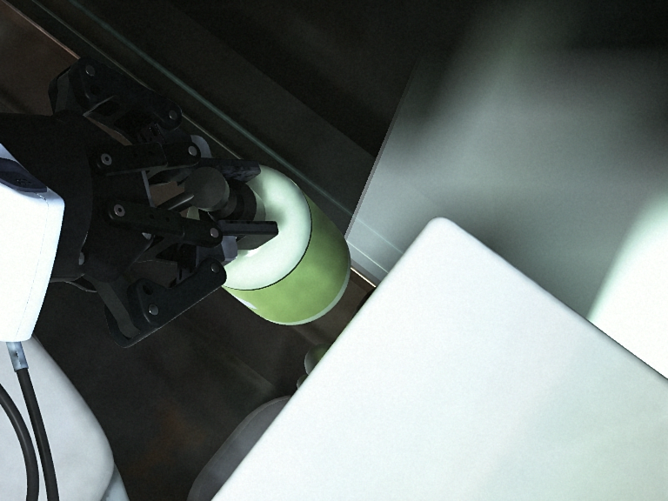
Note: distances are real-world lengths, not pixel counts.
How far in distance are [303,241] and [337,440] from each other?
0.099 m

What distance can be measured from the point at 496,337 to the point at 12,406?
28.4cm

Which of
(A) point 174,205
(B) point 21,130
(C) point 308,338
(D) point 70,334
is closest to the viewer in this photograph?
(B) point 21,130

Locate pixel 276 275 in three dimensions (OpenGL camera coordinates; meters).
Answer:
(-0.028, -0.012, -1.257)

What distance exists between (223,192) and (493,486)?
0.194m

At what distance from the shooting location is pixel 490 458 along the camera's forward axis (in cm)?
124.4

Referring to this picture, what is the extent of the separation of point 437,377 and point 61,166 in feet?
0.777

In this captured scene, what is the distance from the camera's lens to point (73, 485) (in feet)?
5.224

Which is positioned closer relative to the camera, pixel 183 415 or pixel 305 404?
pixel 305 404

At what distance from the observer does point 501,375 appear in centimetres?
125.9

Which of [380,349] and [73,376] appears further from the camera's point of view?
[73,376]

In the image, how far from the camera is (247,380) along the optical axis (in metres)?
2.064

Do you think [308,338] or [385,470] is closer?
[385,470]

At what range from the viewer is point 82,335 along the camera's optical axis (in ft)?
6.753

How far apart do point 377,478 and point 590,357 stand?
12.4cm

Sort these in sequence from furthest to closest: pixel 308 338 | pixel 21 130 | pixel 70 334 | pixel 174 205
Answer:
pixel 70 334, pixel 308 338, pixel 174 205, pixel 21 130

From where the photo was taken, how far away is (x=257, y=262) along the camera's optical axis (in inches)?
49.18

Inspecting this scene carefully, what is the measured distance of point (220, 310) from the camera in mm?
2004

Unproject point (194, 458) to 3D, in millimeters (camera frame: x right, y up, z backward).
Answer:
(-110, -164, -2038)

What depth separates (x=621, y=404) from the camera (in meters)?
1.262

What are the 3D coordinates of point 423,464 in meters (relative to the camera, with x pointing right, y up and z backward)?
(0.043, -0.102, -1.239)

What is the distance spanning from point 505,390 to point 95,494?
419 mm

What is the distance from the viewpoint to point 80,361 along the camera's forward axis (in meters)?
2.051
